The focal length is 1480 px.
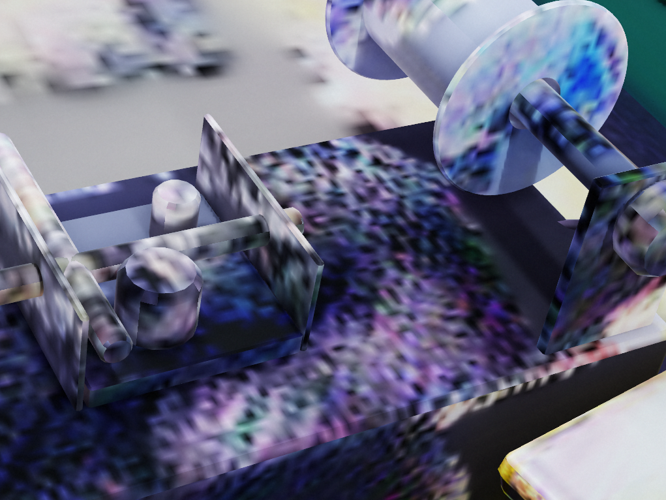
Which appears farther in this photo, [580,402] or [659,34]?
[659,34]

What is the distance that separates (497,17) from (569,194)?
0.164m

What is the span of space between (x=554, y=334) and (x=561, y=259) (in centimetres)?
4.1

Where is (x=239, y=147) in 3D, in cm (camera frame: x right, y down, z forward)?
(-3.3, -3.6, 52.3)

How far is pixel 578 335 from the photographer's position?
0.374 m

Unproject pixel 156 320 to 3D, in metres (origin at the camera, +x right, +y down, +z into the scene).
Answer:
(-0.040, 0.016, 0.337)

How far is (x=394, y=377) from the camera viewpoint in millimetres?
357

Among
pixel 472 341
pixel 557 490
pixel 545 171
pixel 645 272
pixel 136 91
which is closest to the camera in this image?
pixel 557 490

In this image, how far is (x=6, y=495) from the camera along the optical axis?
31.1cm

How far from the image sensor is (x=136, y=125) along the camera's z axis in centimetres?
52.4

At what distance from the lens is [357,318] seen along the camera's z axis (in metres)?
0.372

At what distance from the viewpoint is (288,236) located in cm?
35.2

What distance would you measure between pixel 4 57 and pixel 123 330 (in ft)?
0.817

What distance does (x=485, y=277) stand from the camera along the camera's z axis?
0.393 m

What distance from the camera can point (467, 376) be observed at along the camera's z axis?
14.24 inches

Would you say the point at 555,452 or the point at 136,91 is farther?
the point at 136,91

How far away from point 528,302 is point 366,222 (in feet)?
0.163

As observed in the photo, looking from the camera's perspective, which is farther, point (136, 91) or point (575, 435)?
point (136, 91)

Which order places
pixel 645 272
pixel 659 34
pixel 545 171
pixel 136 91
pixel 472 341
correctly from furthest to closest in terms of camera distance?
pixel 659 34 → pixel 136 91 → pixel 545 171 → pixel 472 341 → pixel 645 272

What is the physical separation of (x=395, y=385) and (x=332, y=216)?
0.065 meters

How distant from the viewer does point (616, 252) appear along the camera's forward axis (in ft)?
1.153

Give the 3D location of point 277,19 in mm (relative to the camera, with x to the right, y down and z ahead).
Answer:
(-22, -93, 596)

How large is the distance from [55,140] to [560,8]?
21.1 cm
